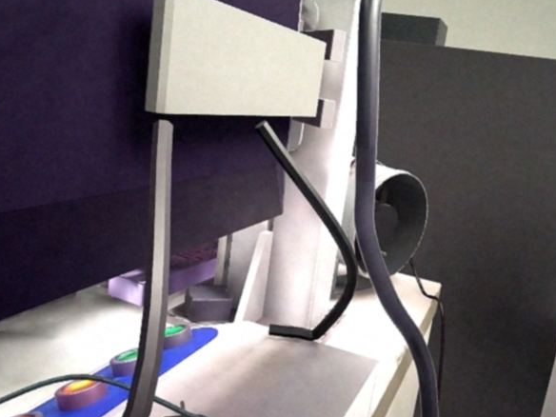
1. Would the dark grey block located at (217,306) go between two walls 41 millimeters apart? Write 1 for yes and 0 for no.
0
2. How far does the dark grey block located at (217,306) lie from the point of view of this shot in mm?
589 millimeters.
